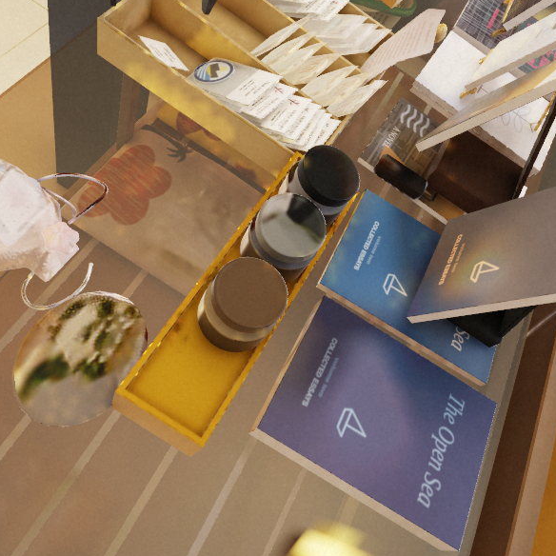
please estimate depth for point 548,281 -> It's about 43.6 cm away.
please estimate depth for point 554,382 -> It's about 57.0 cm away.
please estimate depth for the purple book near 337,401 -> It's about 48.9 cm away.
